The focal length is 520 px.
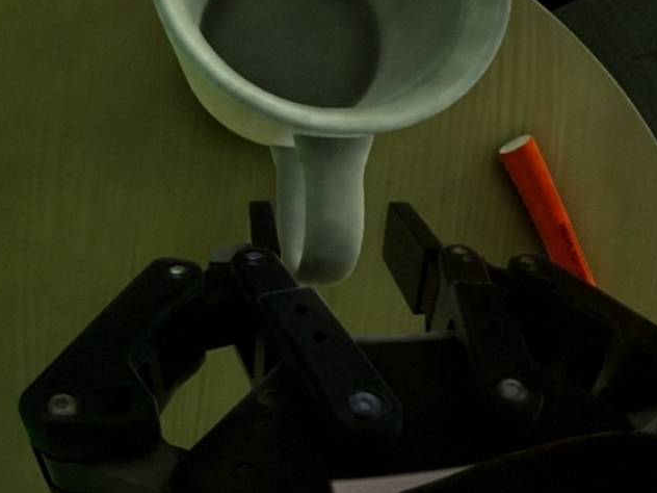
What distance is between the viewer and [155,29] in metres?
0.199

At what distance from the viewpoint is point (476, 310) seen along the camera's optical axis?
0.102 meters

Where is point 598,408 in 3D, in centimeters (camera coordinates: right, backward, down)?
(5.1, -8.6, 3.1)

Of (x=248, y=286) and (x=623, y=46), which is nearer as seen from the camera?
(x=248, y=286)

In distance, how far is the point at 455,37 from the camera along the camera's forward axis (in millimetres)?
124

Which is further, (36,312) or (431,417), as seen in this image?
(36,312)

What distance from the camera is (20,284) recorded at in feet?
0.664

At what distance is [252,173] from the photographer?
0.711 feet

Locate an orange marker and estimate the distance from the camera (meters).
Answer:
(536, 187), 0.227 meters

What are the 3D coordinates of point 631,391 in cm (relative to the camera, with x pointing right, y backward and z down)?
(6.3, -9.2, 3.0)

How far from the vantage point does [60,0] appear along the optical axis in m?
0.188

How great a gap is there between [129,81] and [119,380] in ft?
0.525

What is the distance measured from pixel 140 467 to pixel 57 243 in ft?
0.526

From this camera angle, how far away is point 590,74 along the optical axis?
24.5 cm

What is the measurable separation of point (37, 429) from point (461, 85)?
0.108m

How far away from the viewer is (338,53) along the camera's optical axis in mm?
197

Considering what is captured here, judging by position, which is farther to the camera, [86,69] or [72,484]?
[86,69]

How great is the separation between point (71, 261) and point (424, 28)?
0.560 ft
